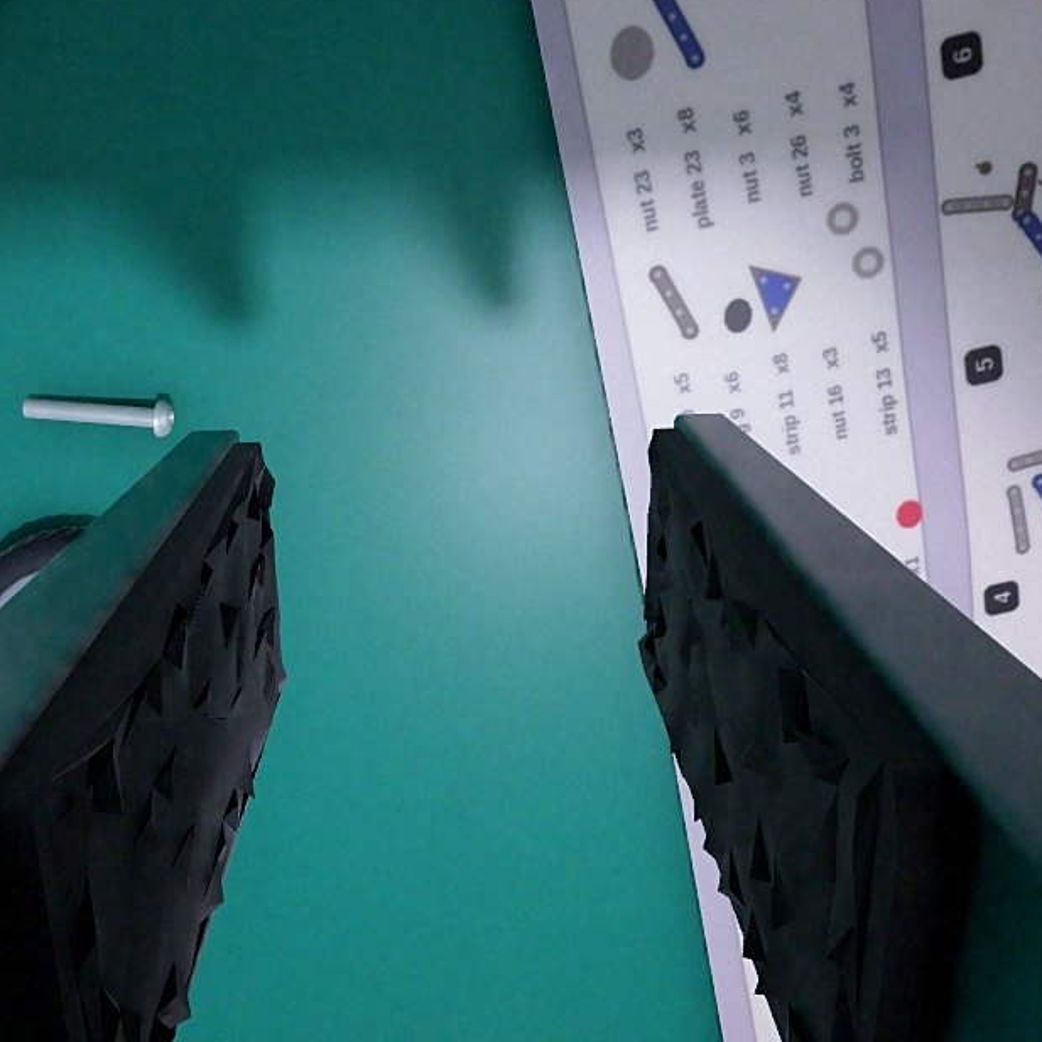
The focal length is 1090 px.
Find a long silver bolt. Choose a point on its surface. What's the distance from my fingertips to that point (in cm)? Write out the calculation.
Where the fingertips would meet: at (460, 559), depth ≈ 9.2 cm
Long silver bolt: at (142, 414), depth ≈ 16.3 cm
Ahead = object depth - fingertip depth = 16.3 - 9.2 = 7.1 cm
Right of the fingertips ≈ -4.7 cm
Down from the fingertips ≈ -1.8 cm
Total distance = √(ahead² + right² + down²) = √(7.1² + (-4.7)² + (-1.8)²) = 8.7 cm
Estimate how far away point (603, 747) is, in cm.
18.8
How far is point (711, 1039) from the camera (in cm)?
20.9
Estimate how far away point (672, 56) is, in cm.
15.0
